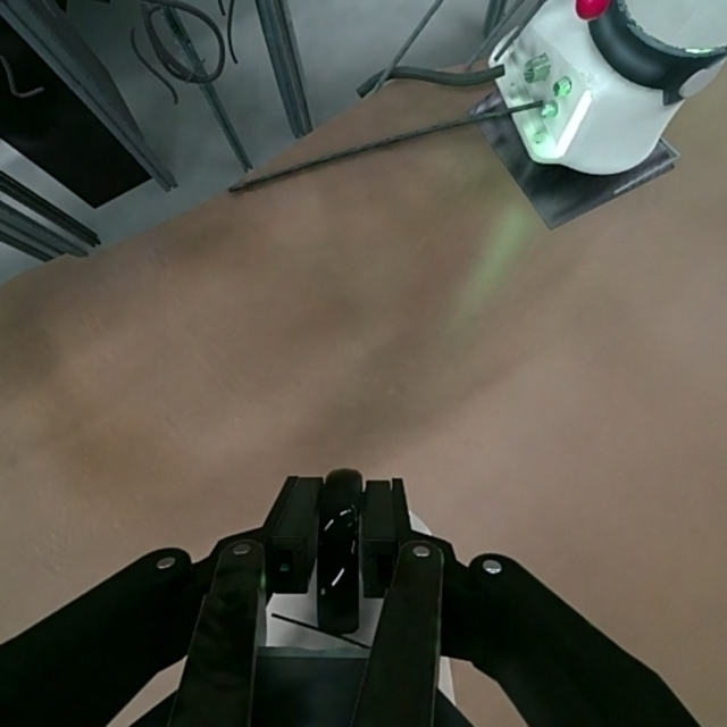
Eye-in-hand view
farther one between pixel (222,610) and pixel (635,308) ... Pixel (635,308).
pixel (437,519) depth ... 413 mm.
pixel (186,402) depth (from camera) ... 441 mm.
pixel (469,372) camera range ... 434 mm.
